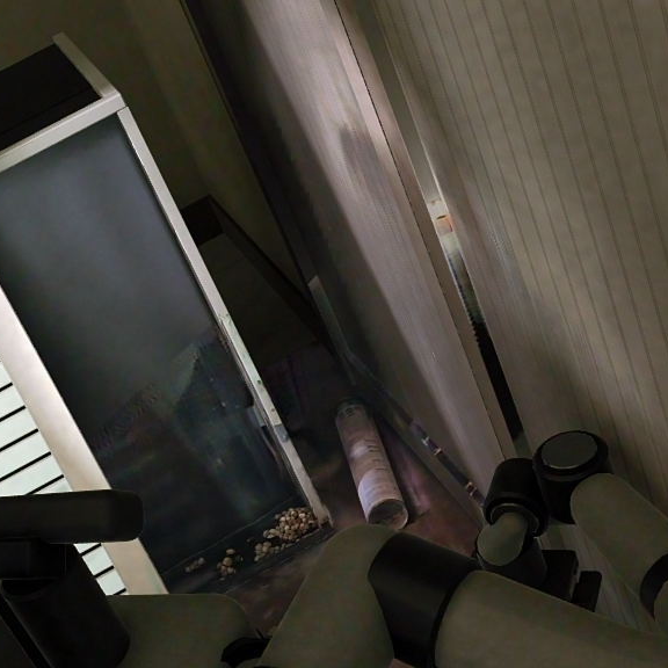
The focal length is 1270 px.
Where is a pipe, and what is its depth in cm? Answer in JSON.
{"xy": [348, 412], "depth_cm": 206.9}
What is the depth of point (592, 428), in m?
1.128
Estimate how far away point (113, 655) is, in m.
0.900
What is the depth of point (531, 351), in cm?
118.0
